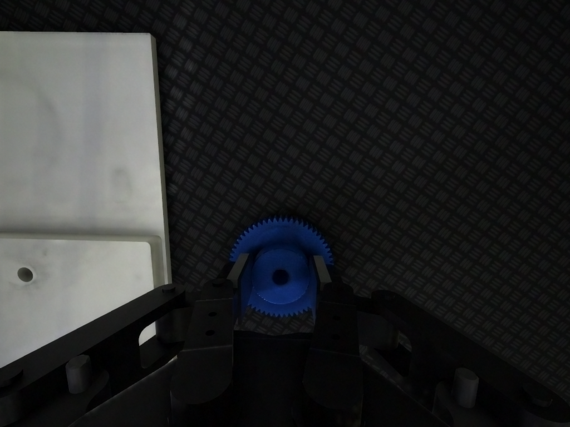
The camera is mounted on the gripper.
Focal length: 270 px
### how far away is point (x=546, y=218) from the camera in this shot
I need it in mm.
165 mm.

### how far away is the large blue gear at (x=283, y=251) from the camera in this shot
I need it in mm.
145 mm.

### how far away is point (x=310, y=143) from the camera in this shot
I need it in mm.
159 mm.

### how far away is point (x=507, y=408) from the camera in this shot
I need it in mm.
60 mm.

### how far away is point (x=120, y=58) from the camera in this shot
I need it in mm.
146 mm.

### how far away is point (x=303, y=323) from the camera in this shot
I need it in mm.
182 mm.

